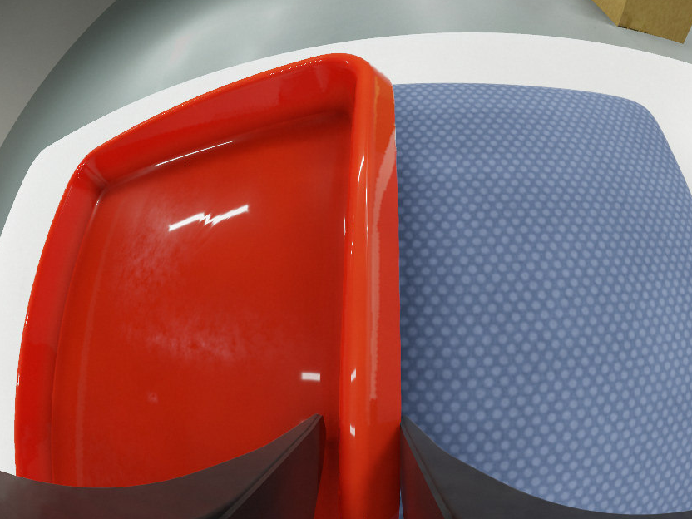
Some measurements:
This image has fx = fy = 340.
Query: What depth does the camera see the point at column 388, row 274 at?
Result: Along the camera's viewing axis, the point at column 388, row 274 is 101 millimetres out.
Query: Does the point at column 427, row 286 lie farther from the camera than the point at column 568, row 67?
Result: nope
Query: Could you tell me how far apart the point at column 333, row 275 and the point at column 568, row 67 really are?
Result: The distance of the point at column 333, row 275 from the point at column 568, row 67 is about 283 millimetres.
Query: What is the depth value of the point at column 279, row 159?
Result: From the look of it, the point at column 279, row 159 is 162 millimetres from the camera.
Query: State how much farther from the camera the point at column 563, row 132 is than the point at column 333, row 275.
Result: The point at column 563, row 132 is more remote from the camera than the point at column 333, row 275 by 28 millimetres.
